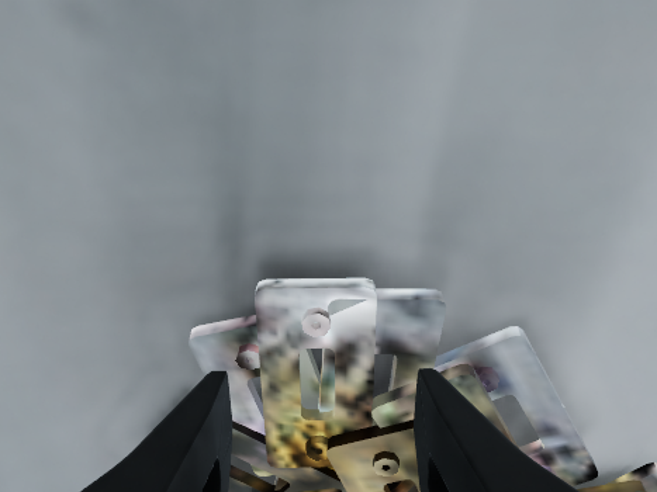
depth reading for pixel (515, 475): 75 millimeters
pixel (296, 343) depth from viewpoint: 126 millimeters
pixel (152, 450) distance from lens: 82 millimeters
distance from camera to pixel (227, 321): 131 millimeters
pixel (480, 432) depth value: 86 millimeters
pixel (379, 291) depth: 124 millimeters
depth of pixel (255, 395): 142 millimeters
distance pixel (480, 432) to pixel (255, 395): 67 millimeters
